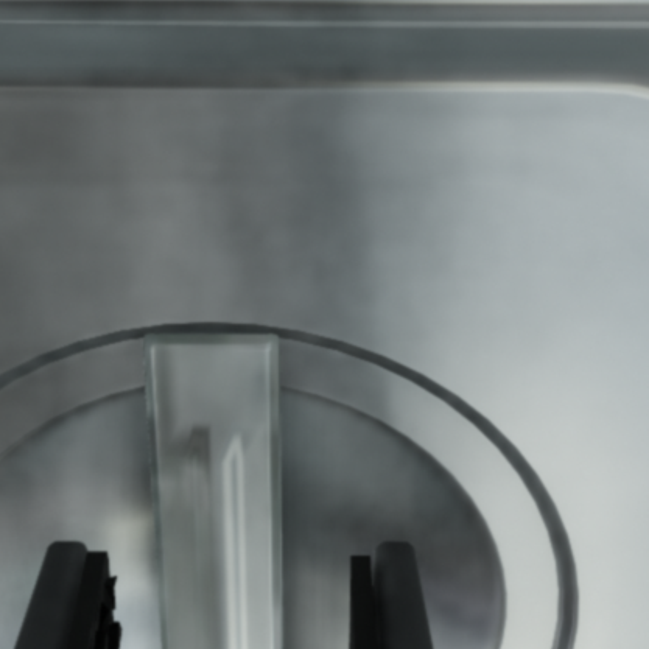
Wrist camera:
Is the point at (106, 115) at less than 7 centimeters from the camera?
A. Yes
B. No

B

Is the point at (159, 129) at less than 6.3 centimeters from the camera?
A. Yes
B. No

B

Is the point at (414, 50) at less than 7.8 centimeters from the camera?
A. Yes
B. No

B

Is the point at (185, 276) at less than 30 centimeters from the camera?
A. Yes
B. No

A

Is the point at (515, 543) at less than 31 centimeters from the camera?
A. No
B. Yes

B

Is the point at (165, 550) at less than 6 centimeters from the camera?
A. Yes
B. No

B

